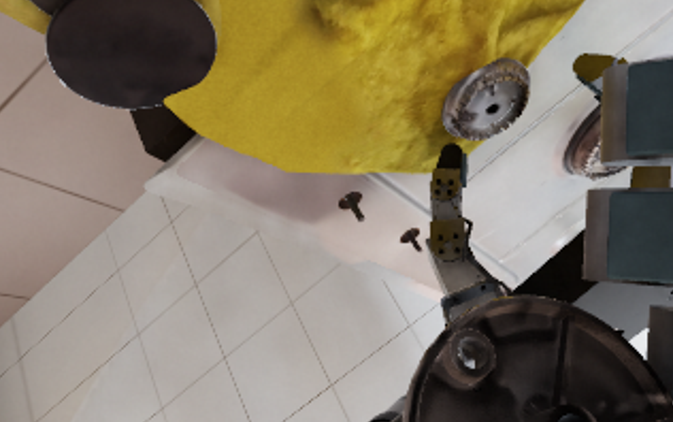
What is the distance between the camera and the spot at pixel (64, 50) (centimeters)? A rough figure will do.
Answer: The camera is 27 centimeters from the spot at pixel (64, 50).
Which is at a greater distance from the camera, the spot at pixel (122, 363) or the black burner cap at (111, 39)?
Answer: The spot at pixel (122, 363) is more distant.
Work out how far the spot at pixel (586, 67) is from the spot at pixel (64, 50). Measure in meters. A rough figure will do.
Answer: Just about 0.30 meters.
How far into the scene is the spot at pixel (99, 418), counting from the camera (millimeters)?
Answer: Somewhere near 1414 millimeters.
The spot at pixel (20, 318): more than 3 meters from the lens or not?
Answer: Nope
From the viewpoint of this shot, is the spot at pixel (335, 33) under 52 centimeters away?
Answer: Yep
